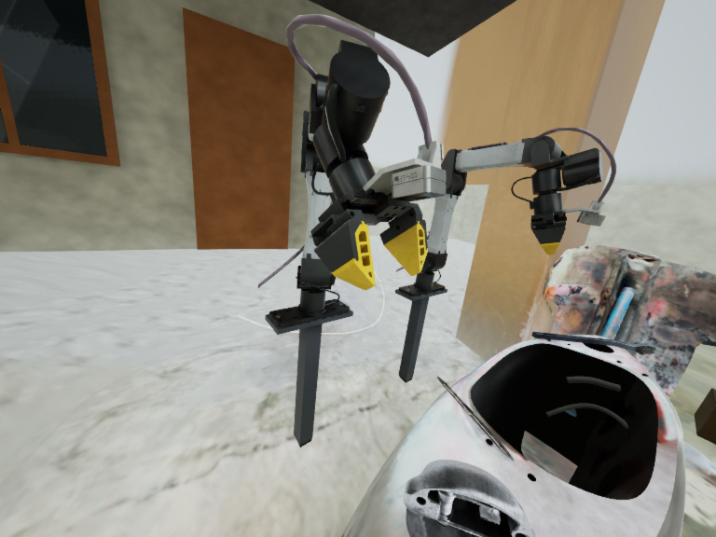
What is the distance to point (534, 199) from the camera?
0.620m

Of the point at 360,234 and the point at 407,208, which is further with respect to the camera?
the point at 407,208

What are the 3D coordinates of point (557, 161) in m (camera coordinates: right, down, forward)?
(0.464, -0.249, 0.578)

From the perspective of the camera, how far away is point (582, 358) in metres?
0.626

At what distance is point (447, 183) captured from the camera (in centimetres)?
76.3

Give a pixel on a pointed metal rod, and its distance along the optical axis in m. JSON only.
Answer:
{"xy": [457, 399], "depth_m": 0.376}

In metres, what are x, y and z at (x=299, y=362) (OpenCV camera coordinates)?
(-0.158, 0.253, 0.671)

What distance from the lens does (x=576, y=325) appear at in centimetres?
104.7

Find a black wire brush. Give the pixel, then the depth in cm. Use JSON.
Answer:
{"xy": [646, 350], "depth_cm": 52.8}

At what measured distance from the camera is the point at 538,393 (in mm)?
627

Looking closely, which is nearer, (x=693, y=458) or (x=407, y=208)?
(x=407, y=208)

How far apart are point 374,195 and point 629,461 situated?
0.646m

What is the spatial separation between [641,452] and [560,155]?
62.4 centimetres

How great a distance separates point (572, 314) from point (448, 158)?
0.880 meters

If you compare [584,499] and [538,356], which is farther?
[538,356]

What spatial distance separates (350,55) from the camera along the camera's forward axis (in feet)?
0.746

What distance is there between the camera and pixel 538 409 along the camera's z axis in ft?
2.059

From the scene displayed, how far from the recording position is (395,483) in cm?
28.0

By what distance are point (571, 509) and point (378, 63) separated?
1.577 ft
